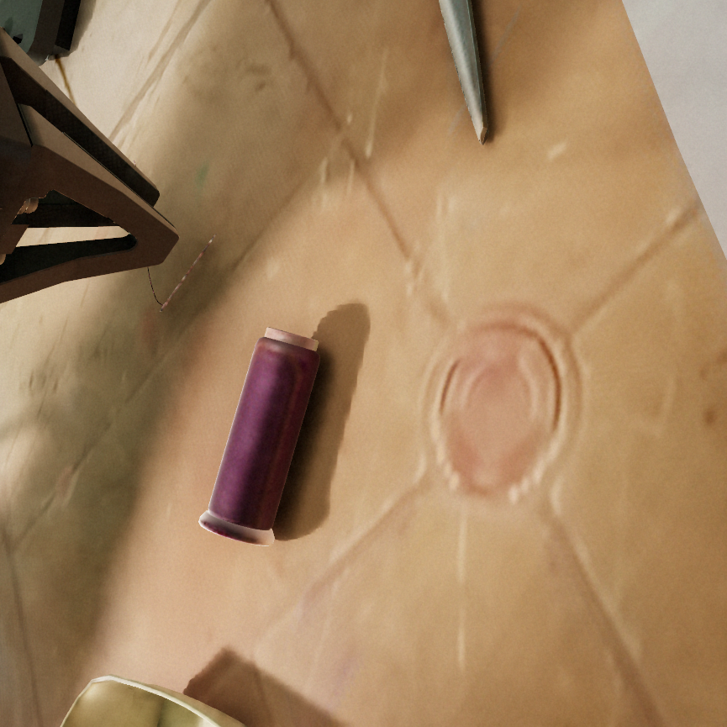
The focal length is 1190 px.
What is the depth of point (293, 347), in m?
0.345
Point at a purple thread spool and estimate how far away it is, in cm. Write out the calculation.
Pixel: (284, 352)
Edge pixels: (233, 539), (299, 335)
Size in the image = sqrt((299 - 233)^2 + (539 - 335)^2) = 214 px
True size ≈ 6.1 cm
Depth = focal length * true size / size in the image = 1190 * 6.1 / 214 = 33.9 cm
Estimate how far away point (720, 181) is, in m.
0.199
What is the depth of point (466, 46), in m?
0.332
